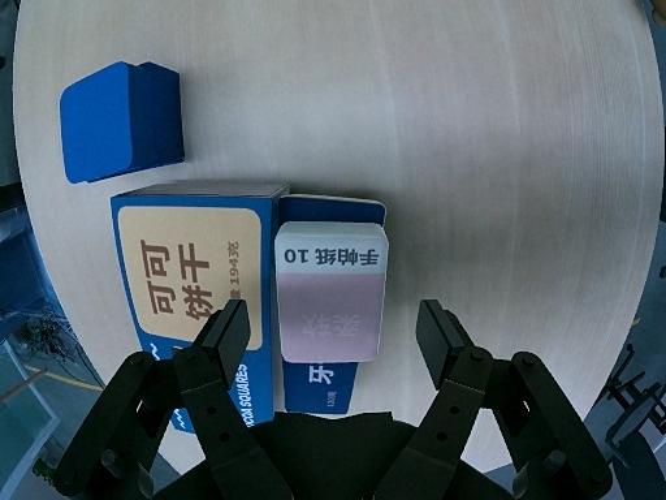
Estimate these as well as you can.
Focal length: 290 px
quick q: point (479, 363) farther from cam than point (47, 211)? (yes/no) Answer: No
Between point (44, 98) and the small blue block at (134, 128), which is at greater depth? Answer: Point (44, 98)
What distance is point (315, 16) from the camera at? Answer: 5.6in
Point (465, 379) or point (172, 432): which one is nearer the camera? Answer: Point (465, 379)
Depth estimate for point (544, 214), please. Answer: 7.3in
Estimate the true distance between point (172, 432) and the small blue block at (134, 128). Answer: 14.0in
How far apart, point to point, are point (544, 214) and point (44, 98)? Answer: 17.5in
